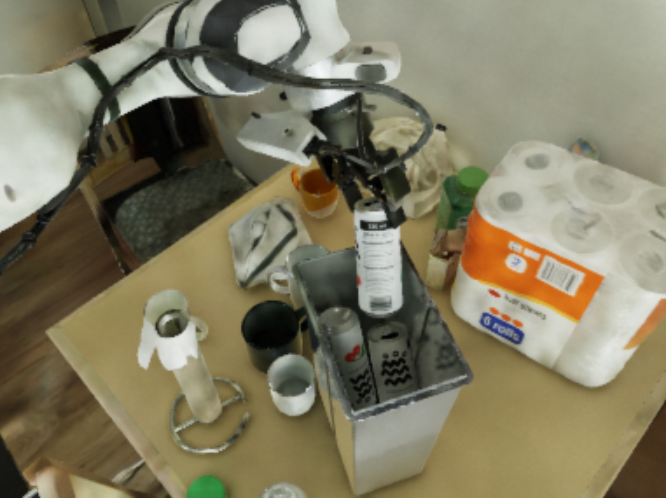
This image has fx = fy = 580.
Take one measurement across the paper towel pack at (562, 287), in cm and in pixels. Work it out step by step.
Physical size ≈ 35.8 cm
Endpoints: (534, 359), (610, 166)
Size in pixels = √((610 − 534)² + (359 − 166)²) = 207 px
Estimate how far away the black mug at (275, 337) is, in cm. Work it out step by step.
Physical size ≈ 10.9 cm
Endpoints: (242, 337), (301, 337)
Size in pixels = 301 − 242 = 59 px
Distance from the camera = focal length × physical size ÷ size in pixels = 580 × 10.9 ÷ 59 = 107.2 cm
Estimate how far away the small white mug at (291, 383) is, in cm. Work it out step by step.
Physical size ≈ 10.0 cm
Endpoints: (291, 354), (291, 415)
Size in pixels = 415 − 354 = 61 px
Distance from the camera = focal length × physical size ÷ size in pixels = 580 × 10.0 ÷ 61 = 95.1 cm
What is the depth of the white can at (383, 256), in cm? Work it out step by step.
Physical size ≈ 5.4 cm
Endpoints: (356, 258), (400, 256)
Size in pixels = √((400 − 356)² + (258 − 256)²) = 44 px
Distance from the camera = focal length × physical size ÷ size in pixels = 580 × 5.4 ÷ 44 = 71.2 cm
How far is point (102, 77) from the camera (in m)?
0.551
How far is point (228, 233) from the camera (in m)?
1.258
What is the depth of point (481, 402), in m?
0.996
